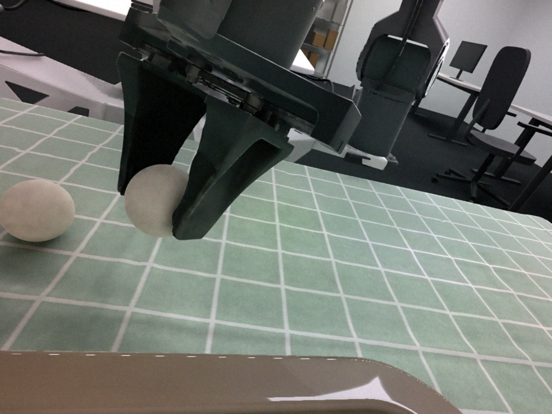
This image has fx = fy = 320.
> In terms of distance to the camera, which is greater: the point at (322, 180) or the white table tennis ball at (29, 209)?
The point at (322, 180) is more distant.
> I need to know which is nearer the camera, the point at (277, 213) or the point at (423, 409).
Should be the point at (423, 409).
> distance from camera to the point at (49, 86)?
I'd estimate 49.0 cm.
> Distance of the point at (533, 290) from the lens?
Somewhere near 32.8 cm.
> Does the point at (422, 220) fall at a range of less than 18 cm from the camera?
no
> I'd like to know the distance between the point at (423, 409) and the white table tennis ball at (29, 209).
The distance is about 21.9 cm.
